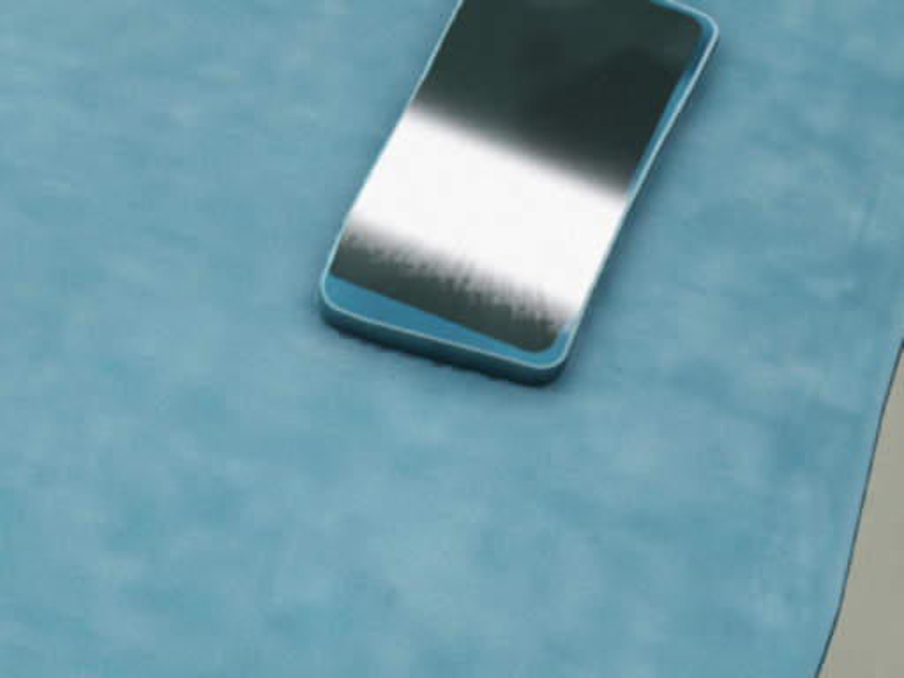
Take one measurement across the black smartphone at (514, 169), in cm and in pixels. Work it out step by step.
Actual size ≈ 7.9 cm
Edges: (399, 115), (627, 222)
Size in pixels = √((627 - 399)² + (222 - 115)²) = 252 px
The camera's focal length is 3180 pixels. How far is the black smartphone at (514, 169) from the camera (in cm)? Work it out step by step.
Distance from the camera = focal length · actual size / size in pixels = 3180 · 7.9 / 252 = 99.7 cm
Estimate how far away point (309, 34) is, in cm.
101.5
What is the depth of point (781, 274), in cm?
97.6
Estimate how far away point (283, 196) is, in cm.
96.7
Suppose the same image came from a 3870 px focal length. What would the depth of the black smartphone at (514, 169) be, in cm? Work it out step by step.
Distance from the camera = focal length · actual size / size in pixels = 3870 · 7.9 / 252 = 121.3 cm
